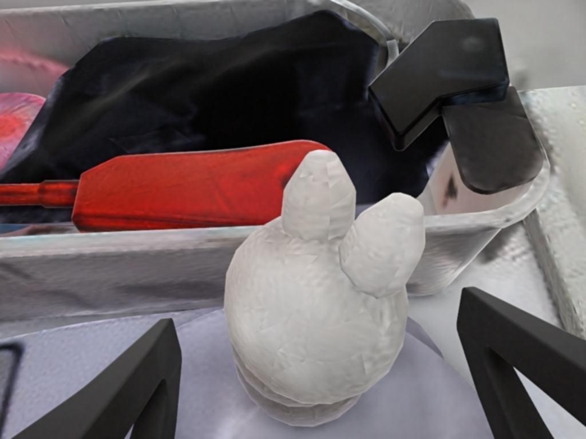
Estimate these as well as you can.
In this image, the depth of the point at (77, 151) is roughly 16.2 cm.
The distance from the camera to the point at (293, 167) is 14.6 cm.
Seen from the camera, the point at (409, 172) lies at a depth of 15.5 cm.
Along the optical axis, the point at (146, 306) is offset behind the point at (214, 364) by 3.4 cm.
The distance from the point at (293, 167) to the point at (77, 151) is 8.1 cm.
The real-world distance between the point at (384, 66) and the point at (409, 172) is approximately 8.8 cm.
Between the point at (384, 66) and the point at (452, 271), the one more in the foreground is the point at (452, 271).
